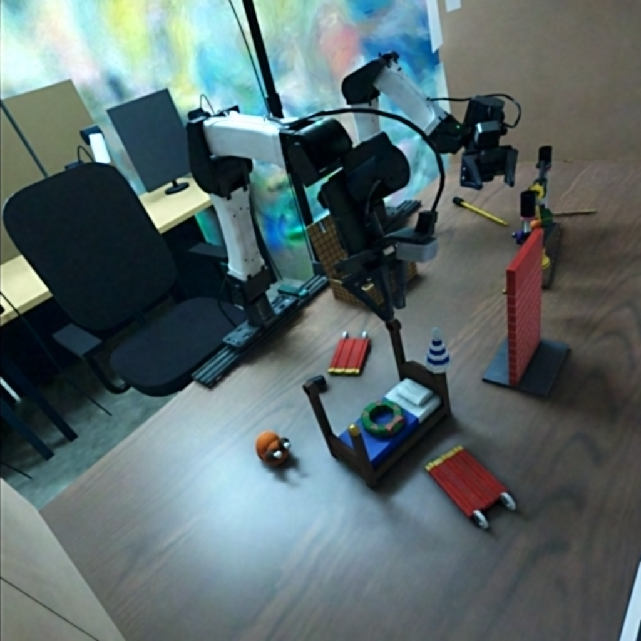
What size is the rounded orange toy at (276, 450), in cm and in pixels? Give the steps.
Real size ≈ 5.7 cm
Opposite edges: (256, 441), (287, 455)
Apparent size = √((287 - 256)² + (455 - 441)²) = 34 px
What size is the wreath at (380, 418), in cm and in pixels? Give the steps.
Real size ≈ 6.7 cm
Opposite edges: (360, 418), (404, 418)
Apparent size = 404 - 360 = 44 px
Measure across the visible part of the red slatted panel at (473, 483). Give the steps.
Real size ≈ 6.6 cm
Opposite edges: (453, 502), (488, 471)
Apparent size = √((488 - 453)² + (502 - 471)²) = 47 px
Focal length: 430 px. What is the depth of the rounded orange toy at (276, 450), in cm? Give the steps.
Distance = focal length × real size / apparent size = 430 × 5.7 / 34 = 72.1 cm
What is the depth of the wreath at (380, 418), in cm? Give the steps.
Distance = focal length × real size / apparent size = 430 × 6.7 / 44 = 65.5 cm
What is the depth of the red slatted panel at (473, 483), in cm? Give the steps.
Distance = focal length × real size / apparent size = 430 × 6.6 / 47 = 60.4 cm
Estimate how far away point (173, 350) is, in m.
1.588
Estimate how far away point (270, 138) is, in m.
0.593
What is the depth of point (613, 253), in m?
0.933
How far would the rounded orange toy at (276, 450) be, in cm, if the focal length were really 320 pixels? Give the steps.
Distance = focal length × real size / apparent size = 320 × 5.7 / 34 = 53.6 cm
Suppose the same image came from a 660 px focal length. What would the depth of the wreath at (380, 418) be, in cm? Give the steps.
Distance = focal length × real size / apparent size = 660 × 6.7 / 44 = 100.5 cm
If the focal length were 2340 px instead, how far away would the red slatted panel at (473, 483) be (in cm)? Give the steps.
Distance = focal length × real size / apparent size = 2340 × 6.6 / 47 = 328.6 cm
